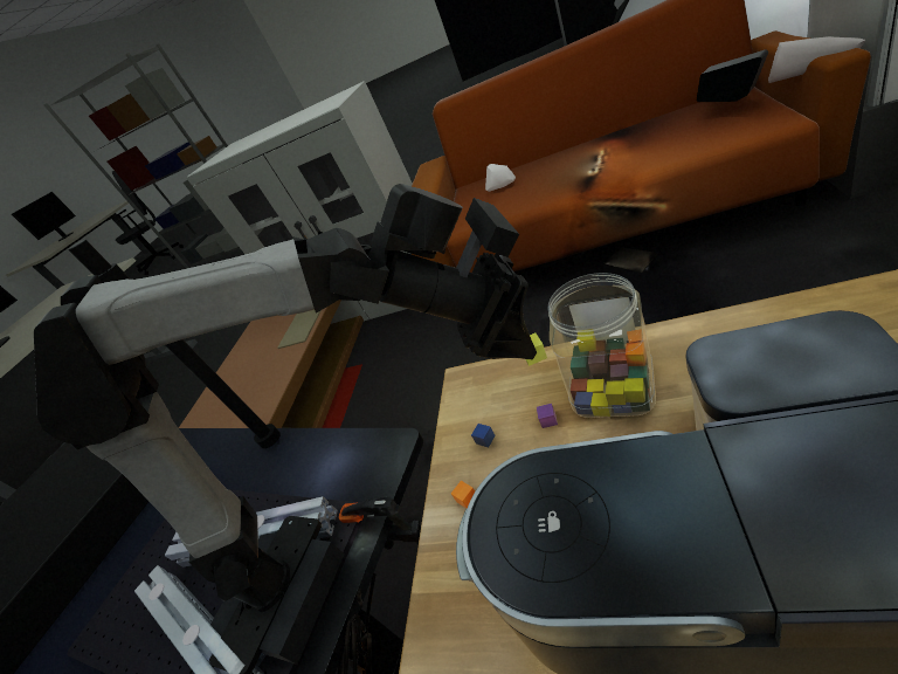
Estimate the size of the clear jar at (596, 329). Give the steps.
True size ~ 21.6 cm
Opposite edges: (586, 275), (614, 416)
Size in the image = sqrt((614 - 586)**2 + (416 - 275)**2) = 144 px
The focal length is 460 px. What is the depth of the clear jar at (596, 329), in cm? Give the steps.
Distance from the camera = focal length * true size / size in the image = 460 * 21.6 / 144 = 69.0 cm
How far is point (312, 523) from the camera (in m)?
0.685
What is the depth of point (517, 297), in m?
0.502
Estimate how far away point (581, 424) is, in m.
0.713
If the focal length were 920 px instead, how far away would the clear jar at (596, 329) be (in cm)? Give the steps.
Distance from the camera = focal length * true size / size in the image = 920 * 21.6 / 144 = 138.0 cm
